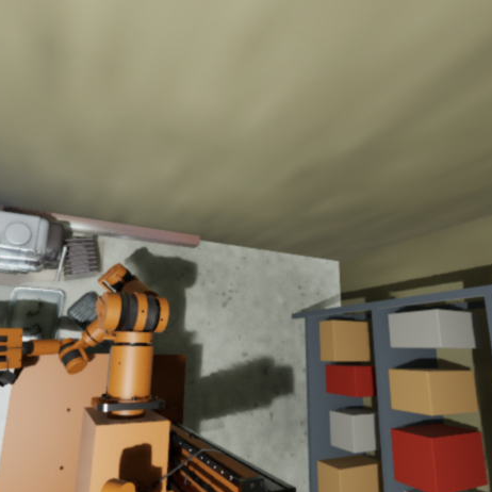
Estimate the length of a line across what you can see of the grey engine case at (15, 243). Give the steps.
Actual size ≈ 24.3 cm
Edge pixels: (11, 273), (20, 214)
Apparent size = √((20 − 11)² + (273 − 214)²) = 60 px
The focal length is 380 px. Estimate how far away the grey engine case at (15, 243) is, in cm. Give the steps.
Distance from the camera = focal length × actual size / apparent size = 380 × 24.3 / 60 = 153.9 cm
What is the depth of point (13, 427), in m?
1.267
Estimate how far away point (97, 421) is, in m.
0.847
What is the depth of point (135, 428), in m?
0.830
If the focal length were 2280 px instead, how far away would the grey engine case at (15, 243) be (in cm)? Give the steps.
Distance from the camera = focal length × actual size / apparent size = 2280 × 24.3 / 60 = 923.4 cm
